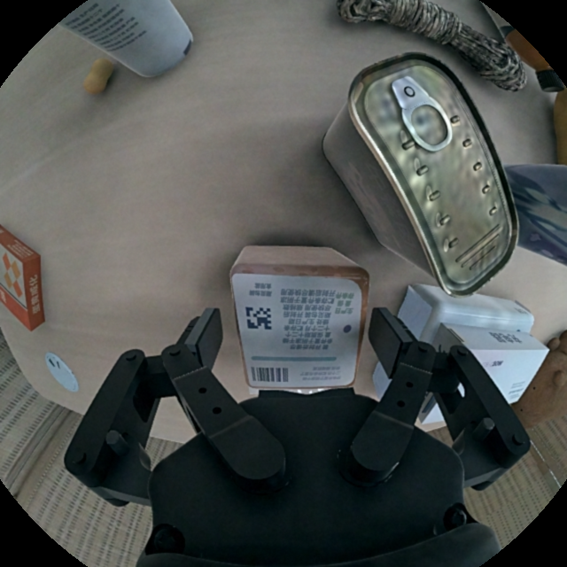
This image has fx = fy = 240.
What distance is the pale blue disc near (57, 371) from the camera at, in millimeters? Reply in plain English. Seen from the camera, the pale blue disc near (57, 371) lies at a depth of 214 millimeters.
Please estimate how far the pale blue disc near (57, 371) lies from the toy peanut near (95, 90). Use millimeters. Reply in plain English. distance from the pale blue disc near (57, 371) to the toy peanut near (95, 90) is roughly 351 millimeters
As seen in the photo, which lies farther from the camera: point (511, 396) or the toy peanut near (95, 90)? Reply in plain English. For point (511, 396) versus the toy peanut near (95, 90), the deeper object is point (511, 396).
Please tell me the depth of the brown snack pack near (293, 296) as seen from the camera. Use millimeters. Reply in plain English. Measured from the camera, the brown snack pack near (293, 296) is 112 millimeters away.
What's the camera depth reading for point (356, 139), in millimeters? Reply in plain English. The scene depth at point (356, 139) is 75 millimeters.
